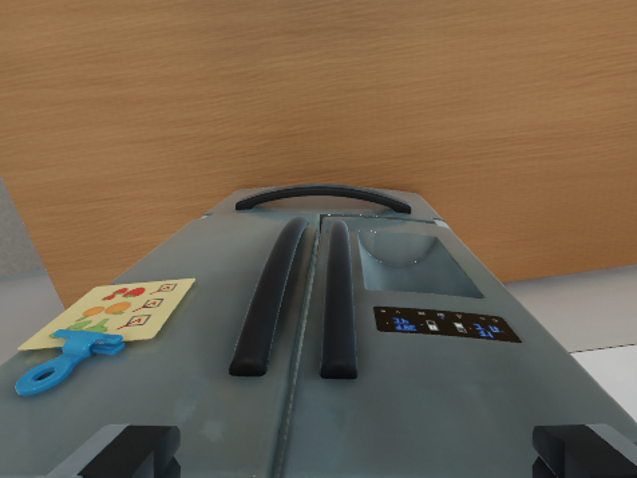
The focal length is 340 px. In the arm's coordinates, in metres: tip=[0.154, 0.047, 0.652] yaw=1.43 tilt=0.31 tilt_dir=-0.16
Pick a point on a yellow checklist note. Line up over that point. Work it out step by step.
Yellow checklist note: pixel (107, 316)
Where the gripper would land: (343, 150)
Offset right in the picture: about -0.167 m
Offset up in the picture: about -0.063 m
Picture right, in the arm's axes = (cos(yaw), sin(yaw)) = (cos(1.43), sin(1.43)) = (0.140, 0.990)
Picture up, in the arm's axes = (-sin(yaw), cos(yaw)) = (-0.990, 0.140)
Move = offset right * picture right + offset up * picture up = -0.167 * (0.140, 0.990) + (-0.063) * (-0.990, 0.140) = (0.039, -0.174) m
New position = tip + move = (0.154, 0.047) + (0.039, -0.174) = (0.193, -0.127) m
Distance to move = sqrt(0.039^2 + (-0.174)^2) = 0.178 m
Lined up before moving (within 0.02 m)? 0.178 >= 0.02, so no
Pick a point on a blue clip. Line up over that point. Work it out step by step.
Blue clip: pixel (84, 340)
Where the gripper would land: (343, 150)
Offset right in the picture: about -0.157 m
Offset up in the picture: about -0.058 m
Picture right, in the arm's axes = (cos(yaw), sin(yaw)) = (cos(1.43), sin(1.43)) = (0.140, 0.990)
Picture up, in the arm's axes = (-sin(yaw), cos(yaw)) = (-0.990, 0.140)
Move = offset right * picture right + offset up * picture up = -0.157 * (0.140, 0.990) + (-0.058) * (-0.990, 0.140) = (0.035, -0.164) m
New position = tip + move = (0.154, 0.047) + (0.035, -0.164) = (0.189, -0.117) m
Distance to move = sqrt(0.035^2 + (-0.164)^2) = 0.168 m
Lined up before moving (within 0.02 m)? 0.168 >= 0.02, so no
